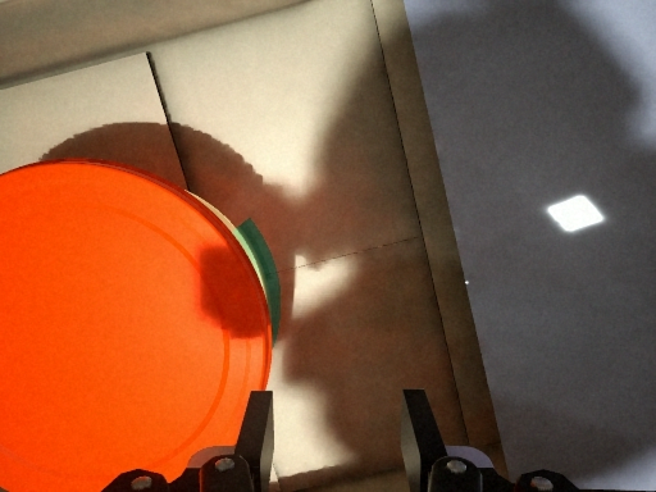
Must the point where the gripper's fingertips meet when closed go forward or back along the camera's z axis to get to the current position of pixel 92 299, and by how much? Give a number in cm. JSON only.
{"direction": "forward", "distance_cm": 4.7}

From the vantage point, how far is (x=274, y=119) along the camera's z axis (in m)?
0.284

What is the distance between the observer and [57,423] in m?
0.231

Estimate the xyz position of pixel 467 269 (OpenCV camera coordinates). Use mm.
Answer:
(66, 11, 251)

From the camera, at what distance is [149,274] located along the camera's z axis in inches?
8.65

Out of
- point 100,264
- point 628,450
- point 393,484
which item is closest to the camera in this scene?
point 100,264

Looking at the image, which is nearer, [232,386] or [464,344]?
[232,386]

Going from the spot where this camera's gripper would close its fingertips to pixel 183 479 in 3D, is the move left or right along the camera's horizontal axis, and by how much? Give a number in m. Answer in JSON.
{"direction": "left", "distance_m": 0.039}

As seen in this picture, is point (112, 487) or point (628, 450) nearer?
point (112, 487)

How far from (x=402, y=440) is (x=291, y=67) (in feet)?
0.647

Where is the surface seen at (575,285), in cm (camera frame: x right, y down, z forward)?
(11.2, 1.8, 23.8)

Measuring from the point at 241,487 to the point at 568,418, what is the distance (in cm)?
19.3

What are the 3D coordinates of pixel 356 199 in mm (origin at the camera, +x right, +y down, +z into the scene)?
(16, -26, 292)

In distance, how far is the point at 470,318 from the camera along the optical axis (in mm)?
299

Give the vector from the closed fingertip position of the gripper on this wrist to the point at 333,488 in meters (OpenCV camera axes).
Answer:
(0.000, 0.089, 0.141)

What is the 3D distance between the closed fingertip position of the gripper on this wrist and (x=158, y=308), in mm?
94

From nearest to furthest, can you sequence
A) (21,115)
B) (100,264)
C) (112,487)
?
(112,487) → (100,264) → (21,115)

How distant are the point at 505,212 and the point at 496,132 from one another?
36 mm

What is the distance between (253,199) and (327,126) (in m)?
0.057

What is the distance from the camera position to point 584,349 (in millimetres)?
244

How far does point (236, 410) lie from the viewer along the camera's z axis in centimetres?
22.9

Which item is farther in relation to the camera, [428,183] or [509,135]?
[428,183]

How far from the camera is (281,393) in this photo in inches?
12.24

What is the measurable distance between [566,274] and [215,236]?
0.514 feet

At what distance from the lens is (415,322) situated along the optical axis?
0.996 feet

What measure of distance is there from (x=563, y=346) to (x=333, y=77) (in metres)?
0.177

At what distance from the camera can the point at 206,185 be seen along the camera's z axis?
290 millimetres
